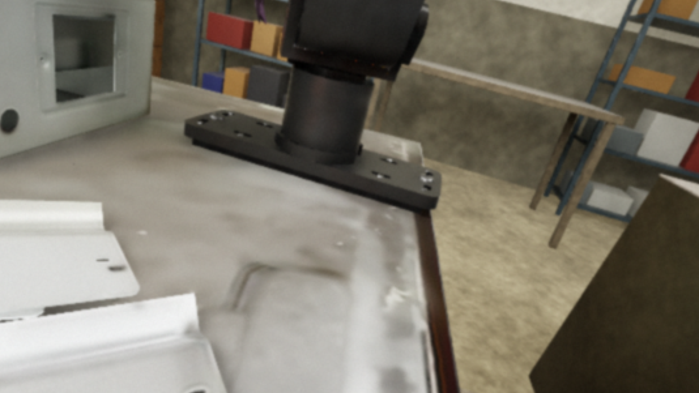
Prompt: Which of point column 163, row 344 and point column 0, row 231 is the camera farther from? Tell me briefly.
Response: Point column 0, row 231, by depth.

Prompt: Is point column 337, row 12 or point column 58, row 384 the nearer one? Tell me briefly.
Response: Point column 58, row 384.

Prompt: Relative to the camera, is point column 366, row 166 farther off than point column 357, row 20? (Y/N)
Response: Y

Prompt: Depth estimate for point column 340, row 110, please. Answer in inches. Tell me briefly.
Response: Looks like 11.3 inches.

